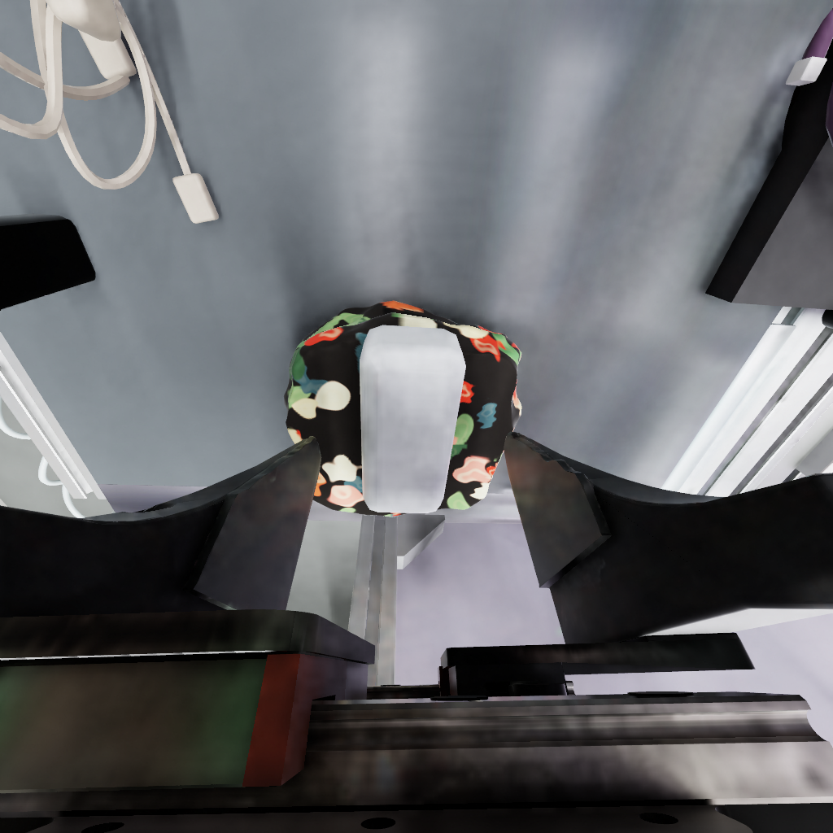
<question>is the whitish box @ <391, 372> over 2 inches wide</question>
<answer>nope</answer>
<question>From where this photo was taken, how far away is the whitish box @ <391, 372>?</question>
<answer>around 0.121 meters</answer>
